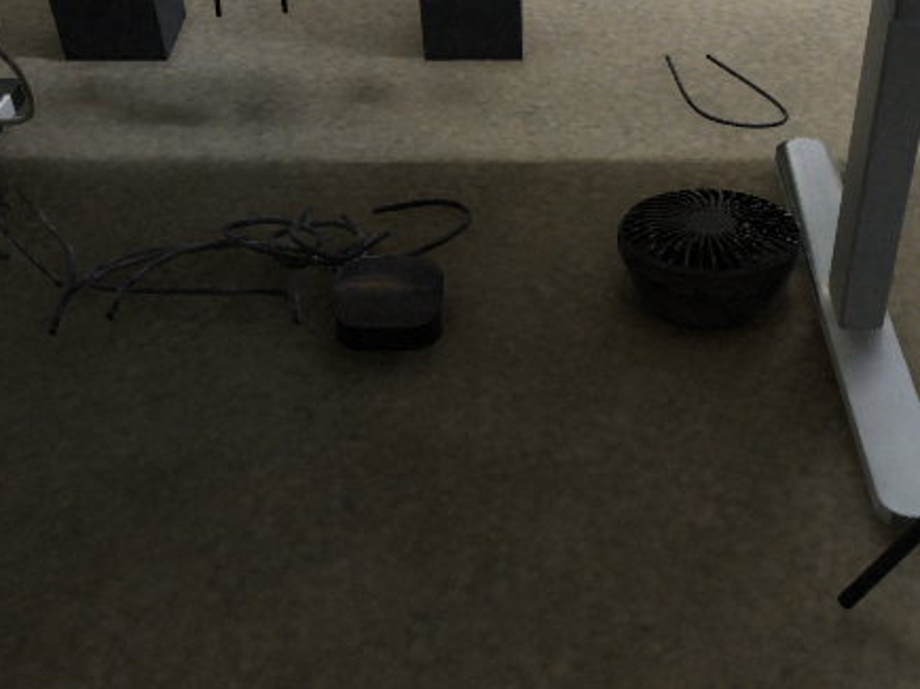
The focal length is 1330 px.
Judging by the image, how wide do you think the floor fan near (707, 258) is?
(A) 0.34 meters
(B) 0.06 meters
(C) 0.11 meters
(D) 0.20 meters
D

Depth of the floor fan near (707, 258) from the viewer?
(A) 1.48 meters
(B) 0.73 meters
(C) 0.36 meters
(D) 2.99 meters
A

